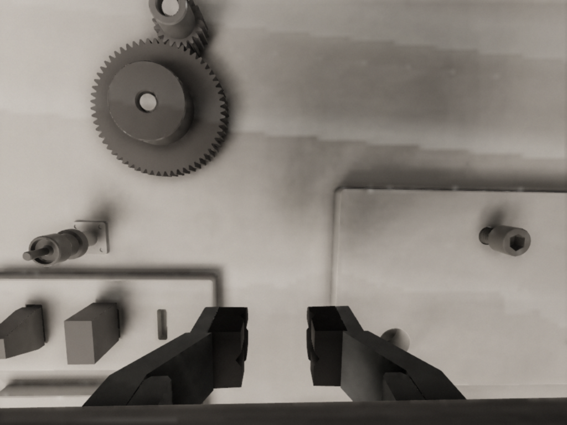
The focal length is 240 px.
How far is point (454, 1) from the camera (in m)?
0.120
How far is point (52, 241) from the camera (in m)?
0.101
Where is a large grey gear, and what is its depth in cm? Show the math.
Pixel: (127, 125)
Endpoints: (126, 43), (190, 171)
Span in pixels = √((190 − 126)² + (171 − 43)²) = 143 px
Physical span ≈ 6.4 cm
Depth = focal length × physical span ÷ span in pixels = 240 × 6.4 ÷ 143 = 10.7 cm
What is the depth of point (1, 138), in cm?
12.0
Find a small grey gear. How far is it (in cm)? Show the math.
Pixel: (181, 30)
Endpoints: (153, 27), (207, 27)
Span in pixels = 207 − 153 = 54 px
Physical span ≈ 2.4 cm
Depth = focal length × physical span ÷ span in pixels = 240 × 2.4 ÷ 54 = 10.7 cm
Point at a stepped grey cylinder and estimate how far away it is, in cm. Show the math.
Pixel: (51, 249)
Endpoints: (51, 234), (59, 263)
Span in pixels = √((59 − 51)² + (263 − 234)²) = 30 px
Physical span ≈ 1.3 cm
Depth = focal length × physical span ÷ span in pixels = 240 × 1.3 ÷ 30 = 10.4 cm
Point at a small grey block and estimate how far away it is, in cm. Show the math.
Pixel: (95, 325)
Endpoints: (90, 304), (94, 364)
Span in pixels = √((94 − 90)² + (364 − 304)²) = 60 px
Physical span ≈ 2.7 cm
Depth = focal length × physical span ÷ span in pixels = 240 × 2.7 ÷ 60 = 10.8 cm
